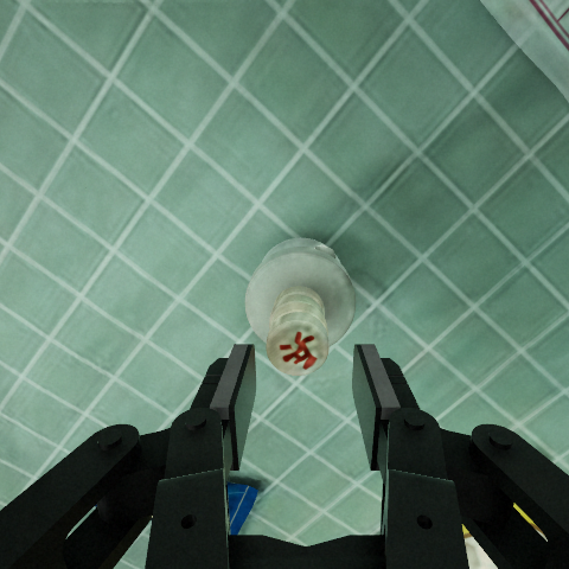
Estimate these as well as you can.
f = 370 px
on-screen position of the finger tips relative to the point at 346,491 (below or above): above
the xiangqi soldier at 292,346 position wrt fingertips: 5 mm left, 3 mm up, 15 mm forward
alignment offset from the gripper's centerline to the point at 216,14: 42 mm left, 136 mm up
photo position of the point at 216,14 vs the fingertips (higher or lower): higher
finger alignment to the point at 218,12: 41 mm left, 137 mm up
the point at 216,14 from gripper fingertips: 175 mm
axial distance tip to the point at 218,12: 101 mm
